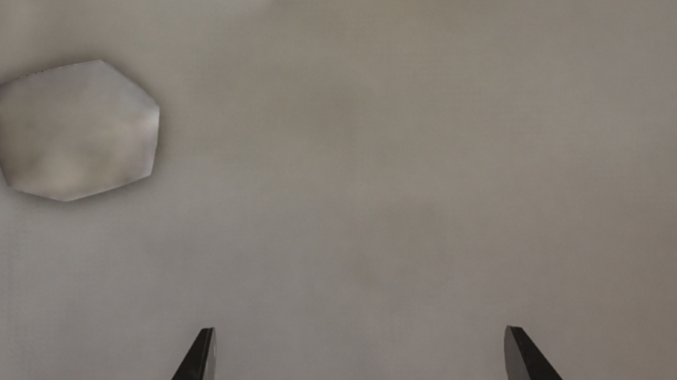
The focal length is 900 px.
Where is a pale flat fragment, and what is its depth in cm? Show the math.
Position in the image: (99, 124)
Edges: (62, 67), (93, 193)
Span in the image = √((93 − 62)² + (193 − 67)²) = 130 px
Physical span ≈ 2.8 cm
Depth = focal length × physical span ÷ span in the image = 900 × 2.8 ÷ 130 = 19.4 cm
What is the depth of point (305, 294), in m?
0.202
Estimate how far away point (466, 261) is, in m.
0.203
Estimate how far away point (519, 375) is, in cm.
14.0
